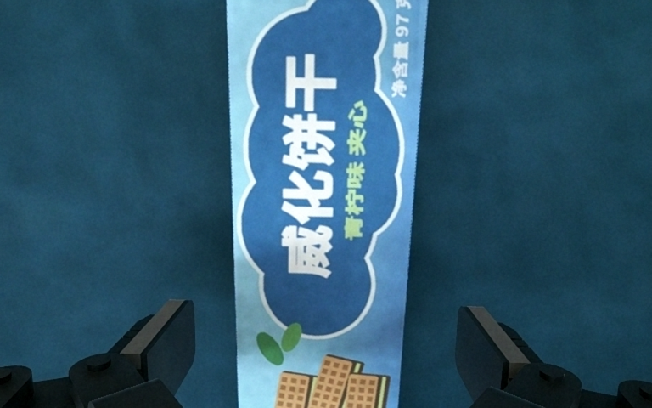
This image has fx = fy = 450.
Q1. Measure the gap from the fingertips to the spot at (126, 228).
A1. About 9.0 centimetres.

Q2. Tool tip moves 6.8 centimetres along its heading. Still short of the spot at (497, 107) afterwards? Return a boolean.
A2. false

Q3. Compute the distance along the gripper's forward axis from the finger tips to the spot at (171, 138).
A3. Estimated 3.3 centimetres.

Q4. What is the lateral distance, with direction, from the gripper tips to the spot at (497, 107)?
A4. Should be 6.6 centimetres right.

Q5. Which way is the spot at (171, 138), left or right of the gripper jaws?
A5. Looks like left.

